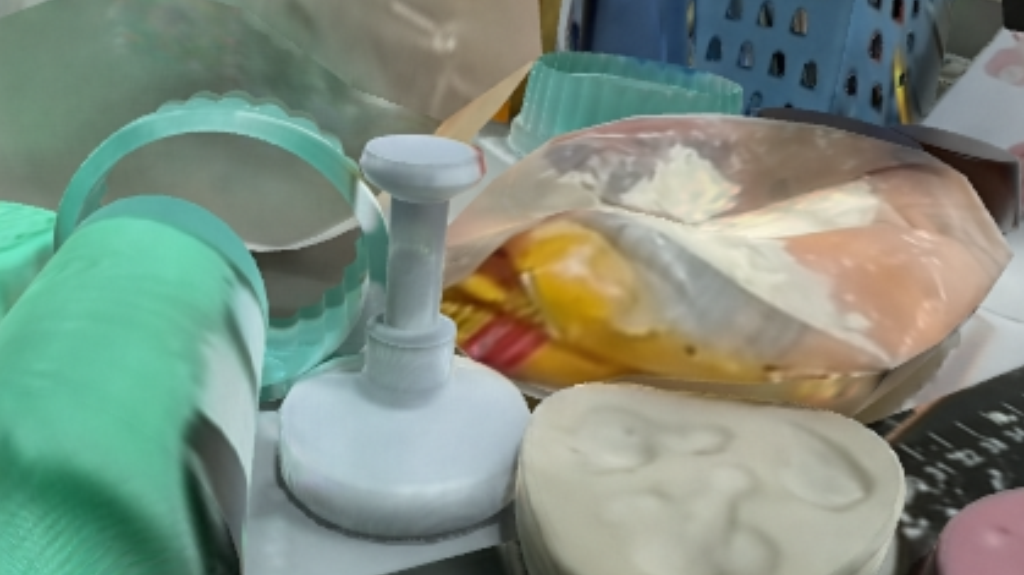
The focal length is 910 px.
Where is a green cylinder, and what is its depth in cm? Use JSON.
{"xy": [23, 563], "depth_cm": 6.6}
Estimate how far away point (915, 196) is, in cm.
19.9
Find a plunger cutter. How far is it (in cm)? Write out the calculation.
Location: (416, 429)
Endpoints: (381, 535), (455, 139)
Apparent size = sqrt((455 - 381)**2 + (535 - 139)**2) = 403 px
Physical size ~ 5.3 cm
Distance = focal length * physical size / apparent size = 910 * 5.3 / 403 = 12.0 cm
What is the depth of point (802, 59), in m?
0.38
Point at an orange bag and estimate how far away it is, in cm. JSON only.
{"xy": [568, 236], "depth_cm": 16.0}
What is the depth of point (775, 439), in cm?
13.4
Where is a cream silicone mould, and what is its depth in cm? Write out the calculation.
Location: (802, 512)
Endpoints: (515, 525), (879, 569)
Apparent size = sqrt((879 - 515)**2 + (569 - 525)**2) = 367 px
Physical size ~ 4.8 cm
Distance = focal length * physical size / apparent size = 910 * 4.8 / 367 = 11.9 cm
